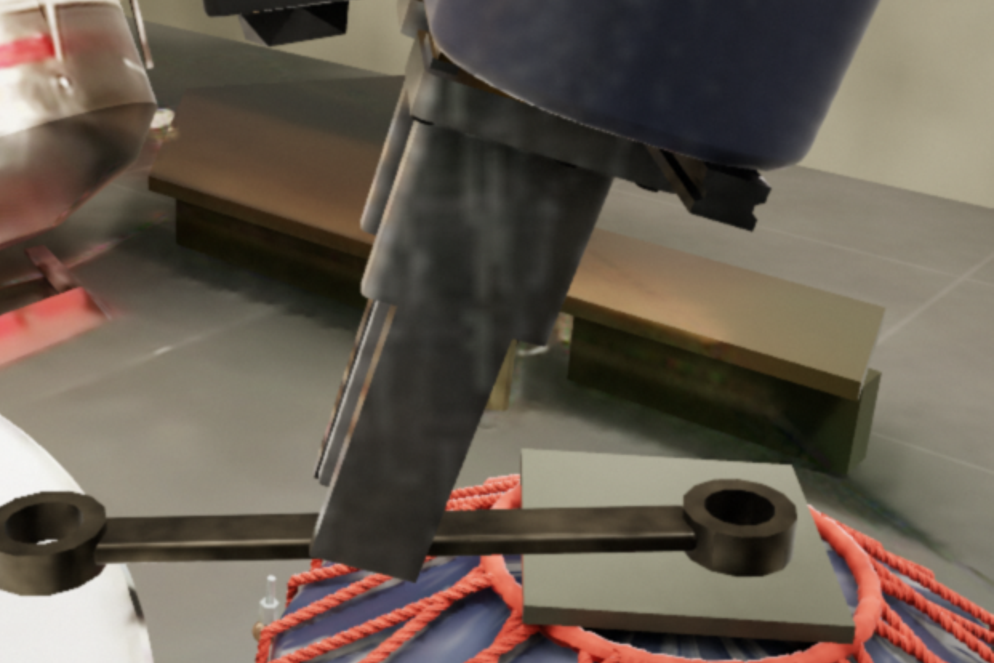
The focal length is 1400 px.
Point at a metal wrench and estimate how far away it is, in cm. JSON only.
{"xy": [759, 513], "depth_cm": 25.3}
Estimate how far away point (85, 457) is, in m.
1.409
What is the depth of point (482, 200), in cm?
20.7
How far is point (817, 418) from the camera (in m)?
1.436
